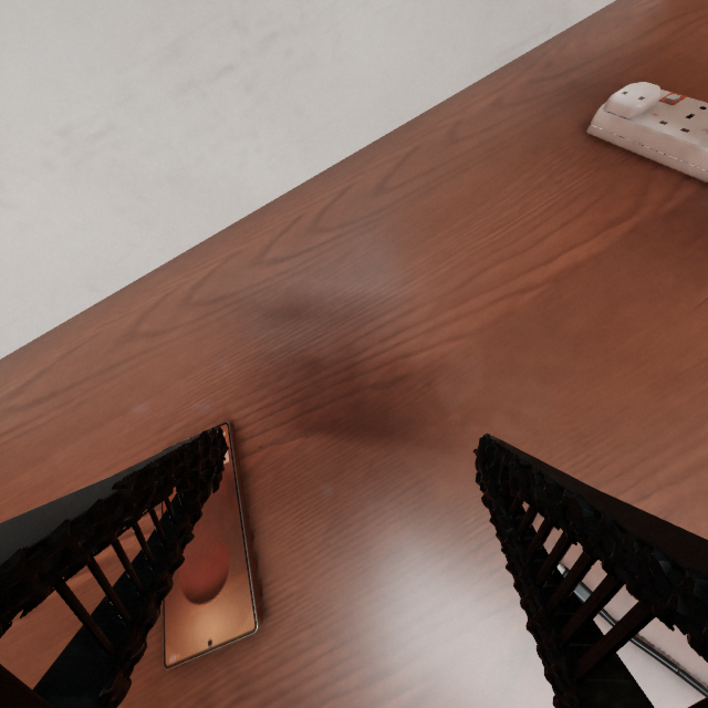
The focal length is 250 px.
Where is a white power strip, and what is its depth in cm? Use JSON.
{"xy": [647, 134], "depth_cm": 27.5}
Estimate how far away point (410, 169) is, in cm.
35.7
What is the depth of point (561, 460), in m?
0.194
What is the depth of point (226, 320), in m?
0.315
